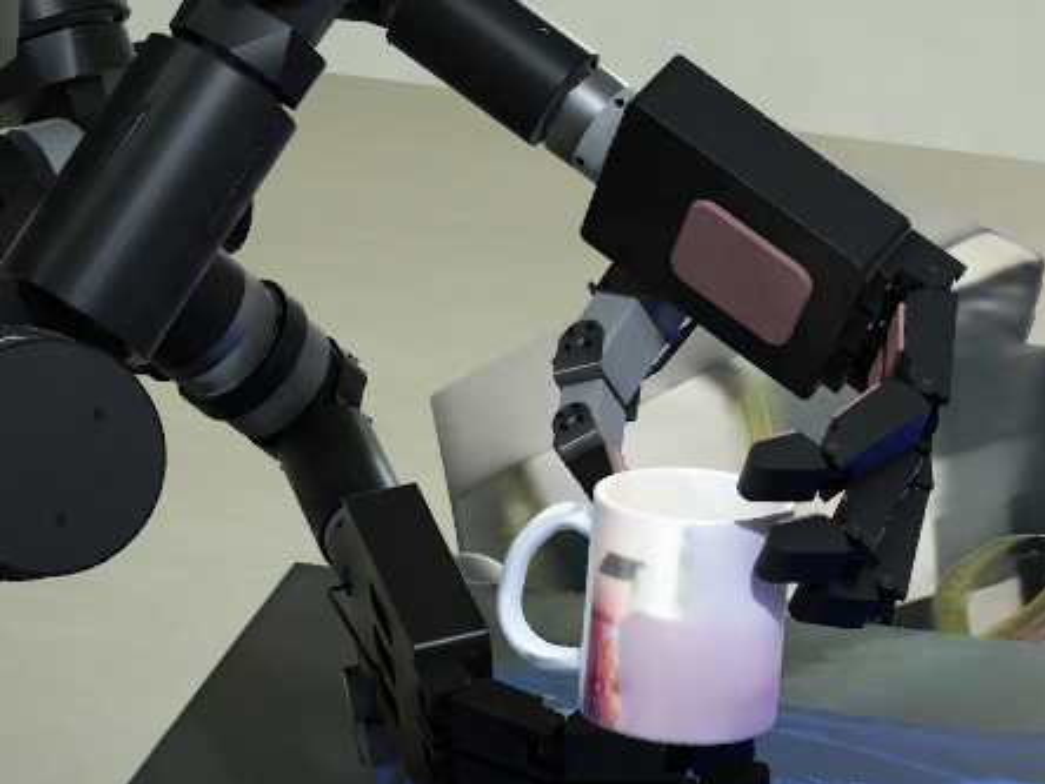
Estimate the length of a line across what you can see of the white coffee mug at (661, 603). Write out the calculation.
True size ~ 12.8 cm
Opposite edges: (496, 589), (785, 615)
Apparent size = sqrt((785 - 496)**2 + (615 - 589)**2) = 290 px
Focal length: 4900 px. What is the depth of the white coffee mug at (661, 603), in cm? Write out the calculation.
Depth = focal length * true size / apparent size = 4900 * 12.8 / 290 = 216.3 cm
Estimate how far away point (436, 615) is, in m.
2.328
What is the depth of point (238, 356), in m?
2.497
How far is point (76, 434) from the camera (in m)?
1.994
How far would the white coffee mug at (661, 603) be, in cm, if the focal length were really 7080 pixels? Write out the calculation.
Depth = focal length * true size / apparent size = 7080 * 12.8 / 290 = 312.5 cm
